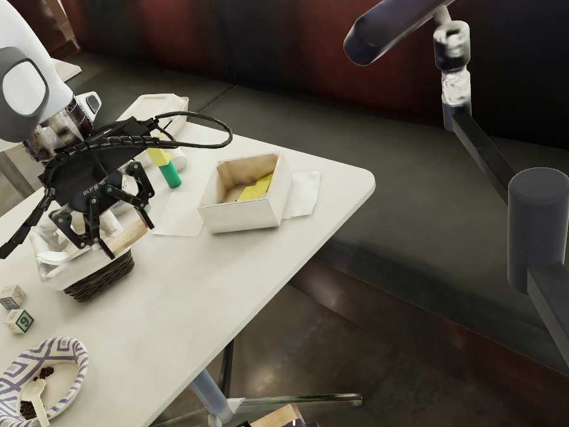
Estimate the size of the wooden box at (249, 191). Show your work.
Physical size ≈ 15.8 cm
Edge pixels: (201, 197), (290, 187)
Size in pixels = √((290 - 201)² + (197 - 187)²) = 90 px
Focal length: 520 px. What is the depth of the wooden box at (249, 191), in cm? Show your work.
Distance from the camera = focal length · physical size / size in pixels = 520 · 15.8 / 90 = 91.3 cm
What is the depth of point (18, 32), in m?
0.56
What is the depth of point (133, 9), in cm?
223.7
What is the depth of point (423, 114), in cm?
139.3
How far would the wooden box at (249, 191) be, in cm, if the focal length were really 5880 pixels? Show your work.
Distance from the camera = focal length · physical size / size in pixels = 5880 · 15.8 / 90 = 1032.3 cm
